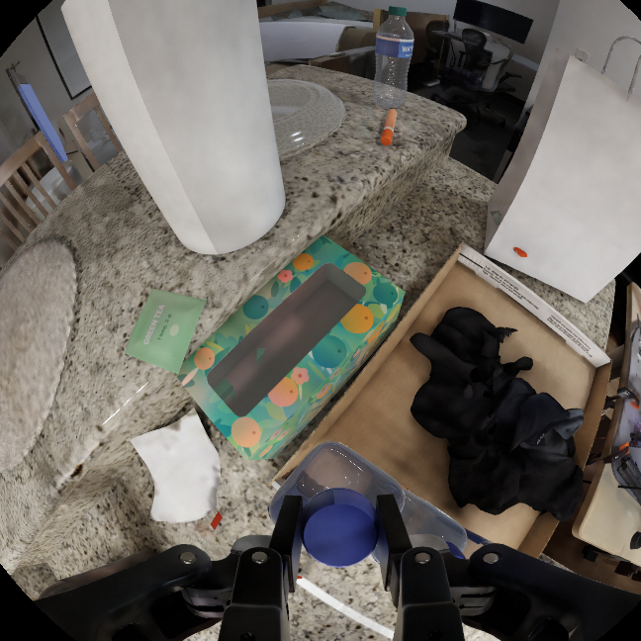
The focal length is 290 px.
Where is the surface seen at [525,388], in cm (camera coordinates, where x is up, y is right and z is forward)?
(-8.0, 23.2, 26.6)

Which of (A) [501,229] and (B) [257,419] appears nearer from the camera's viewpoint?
(B) [257,419]

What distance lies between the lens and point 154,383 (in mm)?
248

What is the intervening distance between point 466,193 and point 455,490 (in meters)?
0.511

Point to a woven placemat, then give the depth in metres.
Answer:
(45, 294), 0.286 metres

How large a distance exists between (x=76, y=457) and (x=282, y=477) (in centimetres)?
23.1

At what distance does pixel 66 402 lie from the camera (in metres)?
0.228

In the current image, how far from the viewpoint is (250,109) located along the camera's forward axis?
17.6 cm

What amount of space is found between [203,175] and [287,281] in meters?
0.140

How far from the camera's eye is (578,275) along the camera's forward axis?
33.7 cm

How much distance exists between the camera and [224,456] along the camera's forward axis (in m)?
0.314

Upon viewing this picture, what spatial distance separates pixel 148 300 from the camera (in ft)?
0.892

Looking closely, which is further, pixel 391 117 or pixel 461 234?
pixel 461 234

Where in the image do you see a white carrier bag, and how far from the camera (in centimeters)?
[621,191], 19.3 centimeters

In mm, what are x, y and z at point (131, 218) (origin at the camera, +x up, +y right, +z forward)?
(141, -271, 333)

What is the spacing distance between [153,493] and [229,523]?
0.368 feet

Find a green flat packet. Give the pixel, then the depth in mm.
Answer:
(166,310), 264 mm

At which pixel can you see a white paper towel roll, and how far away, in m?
(182,127), 0.152 m

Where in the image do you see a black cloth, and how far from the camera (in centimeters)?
(517,482), 23.3 centimeters

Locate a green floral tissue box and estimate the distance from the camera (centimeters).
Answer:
(323, 316), 28.3 centimeters

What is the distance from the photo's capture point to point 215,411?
24.7cm

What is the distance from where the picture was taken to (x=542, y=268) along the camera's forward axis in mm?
369

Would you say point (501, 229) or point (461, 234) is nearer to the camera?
point (501, 229)
